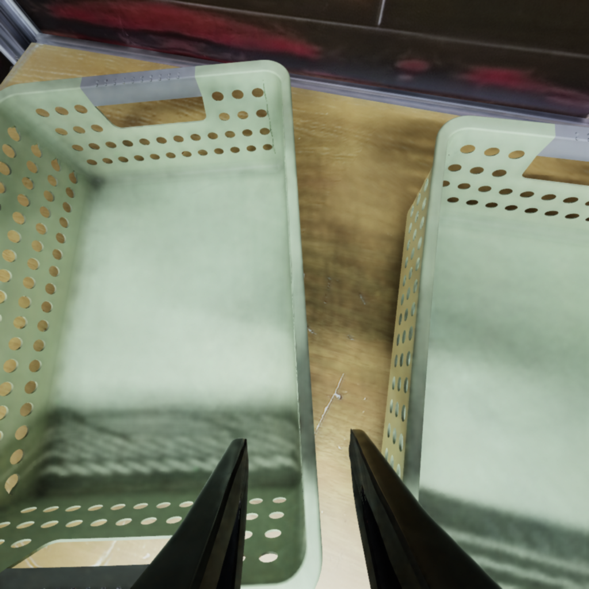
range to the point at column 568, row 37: 216 mm
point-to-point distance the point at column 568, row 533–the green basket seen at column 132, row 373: 319 mm
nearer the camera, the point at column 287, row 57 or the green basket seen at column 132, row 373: the green basket seen at column 132, row 373
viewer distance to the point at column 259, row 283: 224 mm
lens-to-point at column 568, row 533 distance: 169 mm
